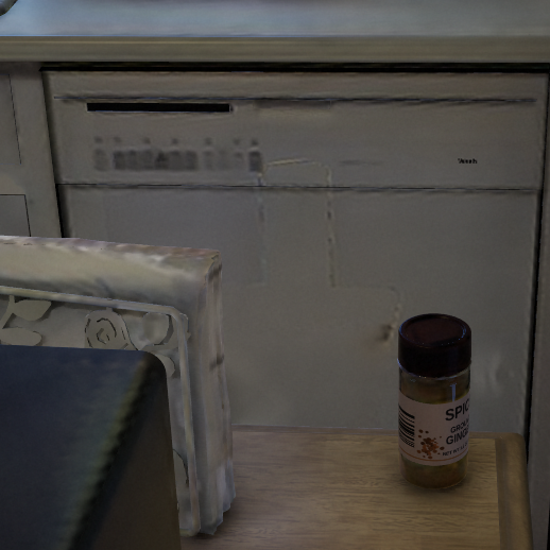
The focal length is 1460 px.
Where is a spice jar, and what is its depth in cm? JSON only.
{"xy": [426, 437], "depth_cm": 89.3}
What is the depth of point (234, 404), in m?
2.006
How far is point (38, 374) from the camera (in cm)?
64.8
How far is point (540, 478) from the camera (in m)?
2.026
